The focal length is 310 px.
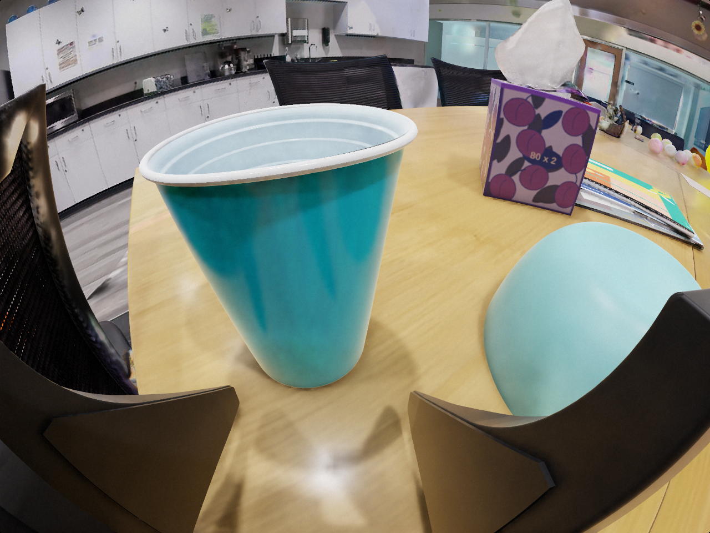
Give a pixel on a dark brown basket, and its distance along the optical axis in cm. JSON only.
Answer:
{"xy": [620, 131], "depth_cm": 88.9}

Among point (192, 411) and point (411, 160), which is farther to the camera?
point (411, 160)

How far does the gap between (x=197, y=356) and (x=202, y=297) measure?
52 millimetres

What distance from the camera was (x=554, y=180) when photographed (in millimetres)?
276

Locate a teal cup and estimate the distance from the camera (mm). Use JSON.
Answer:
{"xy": [304, 270], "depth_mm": 87}

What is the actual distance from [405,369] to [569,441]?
0.430 ft

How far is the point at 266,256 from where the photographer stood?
0.263 ft

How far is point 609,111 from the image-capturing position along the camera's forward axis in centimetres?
90.4

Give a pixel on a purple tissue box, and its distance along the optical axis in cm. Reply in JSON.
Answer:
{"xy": [532, 161], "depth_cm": 27.4}

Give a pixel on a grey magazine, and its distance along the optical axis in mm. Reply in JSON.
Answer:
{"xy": [590, 203], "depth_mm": 313}

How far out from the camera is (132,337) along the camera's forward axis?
16.4cm

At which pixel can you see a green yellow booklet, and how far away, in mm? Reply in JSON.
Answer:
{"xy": [609, 181], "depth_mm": 352}

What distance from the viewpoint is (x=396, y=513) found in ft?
0.314

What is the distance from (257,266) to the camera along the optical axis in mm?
83

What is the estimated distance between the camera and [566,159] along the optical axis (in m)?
0.258

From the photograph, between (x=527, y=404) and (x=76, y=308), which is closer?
(x=527, y=404)

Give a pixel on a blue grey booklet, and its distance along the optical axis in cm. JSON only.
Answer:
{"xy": [633, 209], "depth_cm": 30.0}

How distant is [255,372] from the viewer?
0.497 feet

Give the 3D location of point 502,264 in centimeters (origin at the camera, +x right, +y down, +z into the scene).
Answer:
(11.7, -0.2, 22.3)

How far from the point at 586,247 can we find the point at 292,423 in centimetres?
16.9

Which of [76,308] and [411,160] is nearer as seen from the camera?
[76,308]

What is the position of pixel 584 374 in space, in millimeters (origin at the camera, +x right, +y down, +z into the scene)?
(95, 45, 96)

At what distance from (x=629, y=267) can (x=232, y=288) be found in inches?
7.01
